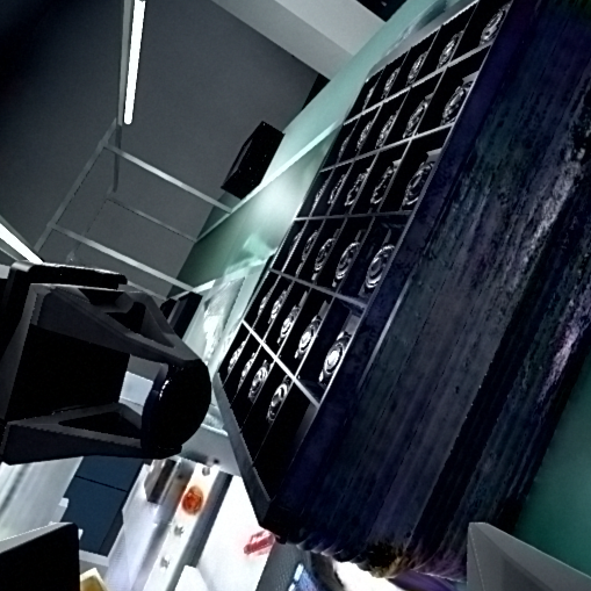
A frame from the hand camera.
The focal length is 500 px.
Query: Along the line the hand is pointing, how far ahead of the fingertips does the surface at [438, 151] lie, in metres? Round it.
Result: Approximately 0.33 m
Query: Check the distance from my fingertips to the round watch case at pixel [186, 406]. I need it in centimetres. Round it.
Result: Approximately 18 cm
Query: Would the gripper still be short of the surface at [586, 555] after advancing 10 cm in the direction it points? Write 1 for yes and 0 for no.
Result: 1
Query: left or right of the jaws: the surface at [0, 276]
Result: Left
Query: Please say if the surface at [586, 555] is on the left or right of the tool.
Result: Right
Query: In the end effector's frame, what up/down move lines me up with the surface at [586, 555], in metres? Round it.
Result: Down: 0.18 m
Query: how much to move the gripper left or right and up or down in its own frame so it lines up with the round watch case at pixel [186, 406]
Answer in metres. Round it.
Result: Left: 0.07 m, down: 0.04 m
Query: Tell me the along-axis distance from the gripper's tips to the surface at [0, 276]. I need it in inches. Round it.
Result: Approximately 8 in
